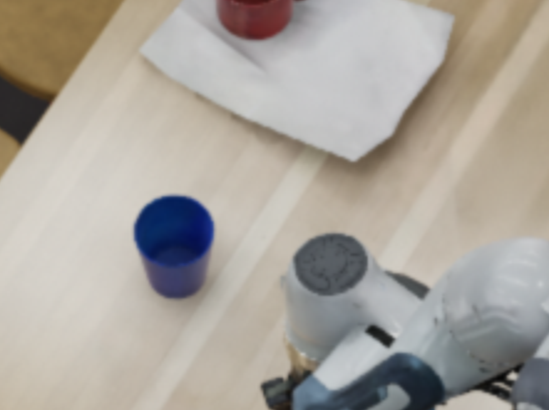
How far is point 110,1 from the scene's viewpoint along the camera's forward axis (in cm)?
510.2

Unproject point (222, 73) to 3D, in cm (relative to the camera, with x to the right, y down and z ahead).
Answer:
(-5.5, -13.8, 468.1)

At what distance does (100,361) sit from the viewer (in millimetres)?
4537

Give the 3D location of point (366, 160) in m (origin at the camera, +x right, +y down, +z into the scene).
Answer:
(0.095, -0.046, 4.637)

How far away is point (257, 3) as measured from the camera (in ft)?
15.47

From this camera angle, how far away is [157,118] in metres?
4.66

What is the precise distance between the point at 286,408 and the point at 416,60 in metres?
0.45

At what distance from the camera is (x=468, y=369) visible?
13.061 feet

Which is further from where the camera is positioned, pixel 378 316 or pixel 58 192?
pixel 58 192

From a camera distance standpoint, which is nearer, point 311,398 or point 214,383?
point 311,398

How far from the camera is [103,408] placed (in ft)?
14.80

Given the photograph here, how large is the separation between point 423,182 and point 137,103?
31.2cm

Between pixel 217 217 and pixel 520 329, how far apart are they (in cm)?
78.9

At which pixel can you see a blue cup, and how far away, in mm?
(165, 232), 4567 mm

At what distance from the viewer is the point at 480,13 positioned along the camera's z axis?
4714 mm

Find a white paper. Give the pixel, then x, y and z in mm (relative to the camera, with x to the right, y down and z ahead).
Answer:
(344, 80), at (72, -129, 4664)

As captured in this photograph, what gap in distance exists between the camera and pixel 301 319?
165.62 inches

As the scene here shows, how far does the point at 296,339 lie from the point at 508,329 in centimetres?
42.5
